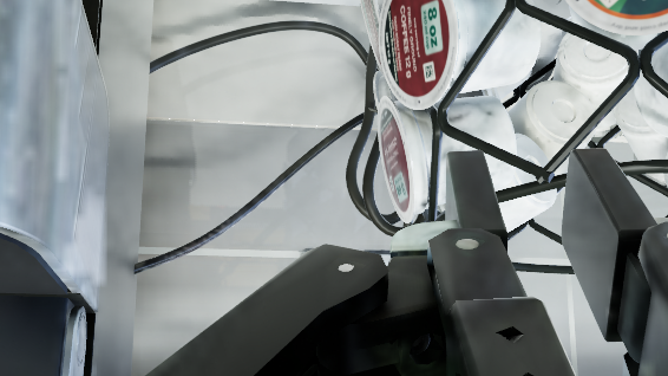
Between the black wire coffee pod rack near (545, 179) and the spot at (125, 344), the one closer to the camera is the black wire coffee pod rack near (545, 179).
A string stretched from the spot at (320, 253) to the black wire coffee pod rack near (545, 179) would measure 0.155 meters.
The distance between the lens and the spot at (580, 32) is 0.261 meters.
